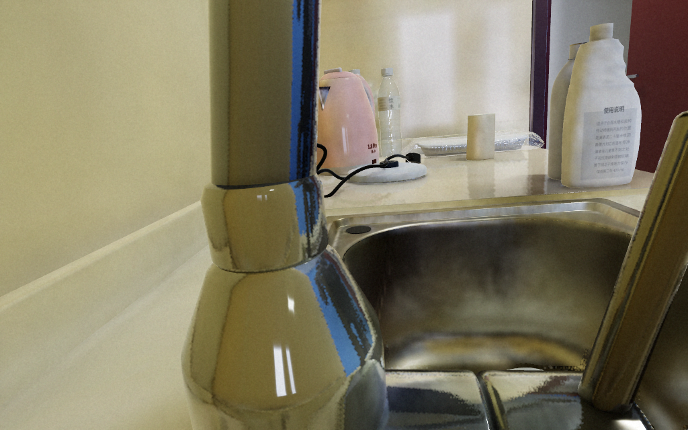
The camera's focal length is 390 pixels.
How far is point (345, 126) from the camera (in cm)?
81.9
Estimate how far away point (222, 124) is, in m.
0.065
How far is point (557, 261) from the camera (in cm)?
46.0
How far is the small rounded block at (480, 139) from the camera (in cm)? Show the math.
True size: about 10.2 cm
Endpoints: (480, 114), (480, 160)
Apparent size = 160 - 114 = 46 px
Distance = focal length * true size / apparent size = 390 * 10.2 / 46 = 86.5 cm
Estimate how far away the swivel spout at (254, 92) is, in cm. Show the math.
True size: about 1.9 cm
Endpoints: (209, 92), (318, 92)
Apparent size = 318 - 209 = 109 px
Distance = focal length * true size / apparent size = 390 * 1.9 / 109 = 6.8 cm
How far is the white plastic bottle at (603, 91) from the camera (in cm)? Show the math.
True size: about 20.5 cm
Endpoints: (598, 186), (607, 22)
Apparent size = sqrt((607 - 598)^2 + (186 - 22)^2) = 164 px
Distance = focal length * true size / apparent size = 390 * 20.5 / 164 = 48.8 cm
